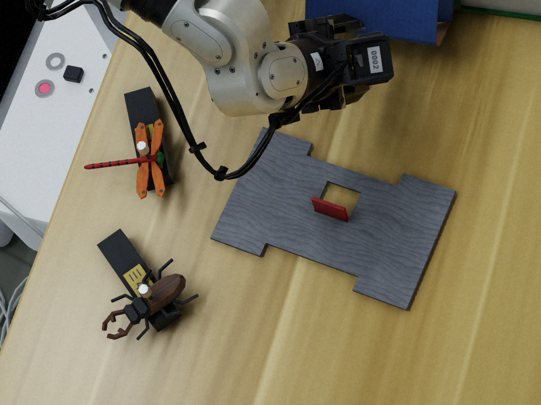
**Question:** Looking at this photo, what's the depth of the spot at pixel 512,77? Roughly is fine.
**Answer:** The distance between the lens and the spot at pixel 512,77 is 114 centimeters.

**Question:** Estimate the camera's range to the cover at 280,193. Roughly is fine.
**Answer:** In camera coordinates, the cover at 280,193 has a depth of 113 centimeters.

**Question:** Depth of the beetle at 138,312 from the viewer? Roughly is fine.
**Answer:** Seen from the camera, the beetle at 138,312 lies at a depth of 107 centimeters.

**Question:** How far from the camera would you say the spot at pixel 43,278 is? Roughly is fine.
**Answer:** The spot at pixel 43,278 is at a depth of 114 centimeters.

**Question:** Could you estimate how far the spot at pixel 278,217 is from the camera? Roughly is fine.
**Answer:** The spot at pixel 278,217 is at a depth of 112 centimeters.

